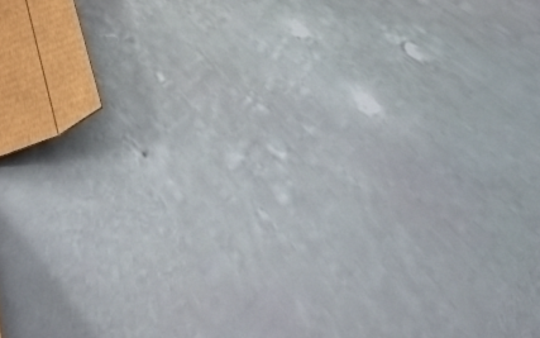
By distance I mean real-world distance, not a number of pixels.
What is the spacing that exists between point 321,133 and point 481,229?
0.415 ft

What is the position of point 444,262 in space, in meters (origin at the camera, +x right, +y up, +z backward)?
(0.114, -0.062, -0.578)

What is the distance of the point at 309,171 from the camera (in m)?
0.573

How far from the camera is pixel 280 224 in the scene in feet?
1.798

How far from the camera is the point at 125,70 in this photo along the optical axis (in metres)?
0.559

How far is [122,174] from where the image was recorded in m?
0.525

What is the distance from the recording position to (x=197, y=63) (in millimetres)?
581

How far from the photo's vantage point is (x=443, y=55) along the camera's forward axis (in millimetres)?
660

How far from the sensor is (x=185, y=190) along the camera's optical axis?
53.5 centimetres

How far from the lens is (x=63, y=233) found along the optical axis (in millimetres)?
494

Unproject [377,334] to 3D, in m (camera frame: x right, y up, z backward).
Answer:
(0.066, -0.103, -0.537)

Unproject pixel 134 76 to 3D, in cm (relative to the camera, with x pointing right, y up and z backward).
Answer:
(-9.1, 6.2, -56.0)

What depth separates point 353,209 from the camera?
1.877 ft
